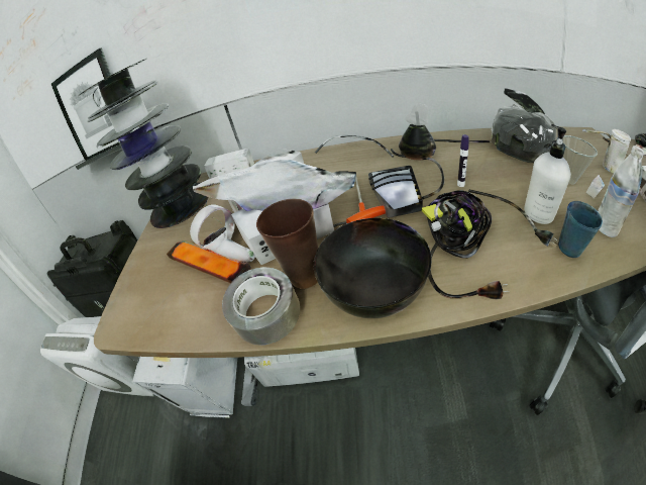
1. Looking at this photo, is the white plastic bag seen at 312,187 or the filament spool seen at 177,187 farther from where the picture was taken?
The filament spool
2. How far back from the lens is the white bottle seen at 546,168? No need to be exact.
About 40 cm
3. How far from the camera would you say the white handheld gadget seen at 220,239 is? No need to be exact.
About 53 cm
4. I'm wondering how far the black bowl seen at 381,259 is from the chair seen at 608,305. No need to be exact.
About 64 cm
